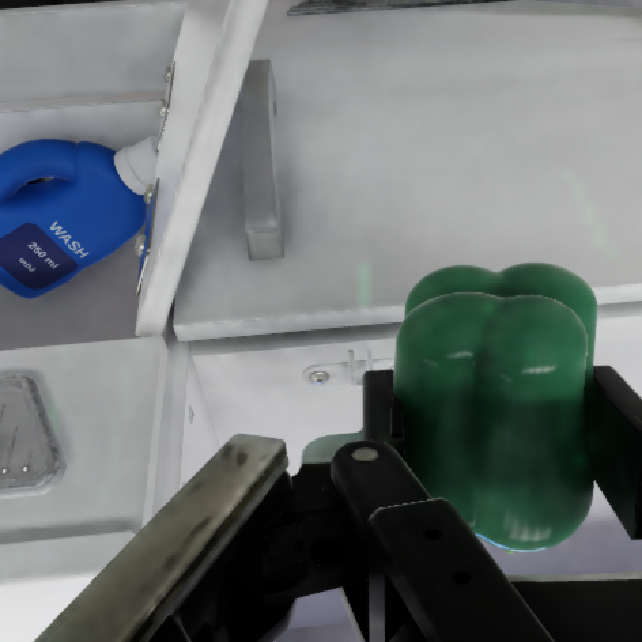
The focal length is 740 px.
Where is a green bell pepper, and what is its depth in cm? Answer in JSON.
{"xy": [482, 444], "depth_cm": 14.4}
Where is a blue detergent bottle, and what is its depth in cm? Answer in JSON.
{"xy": [14, 229], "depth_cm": 39.5}
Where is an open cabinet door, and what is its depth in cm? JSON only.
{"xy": [233, 37], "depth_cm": 19.0}
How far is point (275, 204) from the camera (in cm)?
27.4
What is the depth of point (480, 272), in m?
0.15
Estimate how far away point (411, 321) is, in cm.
14.3
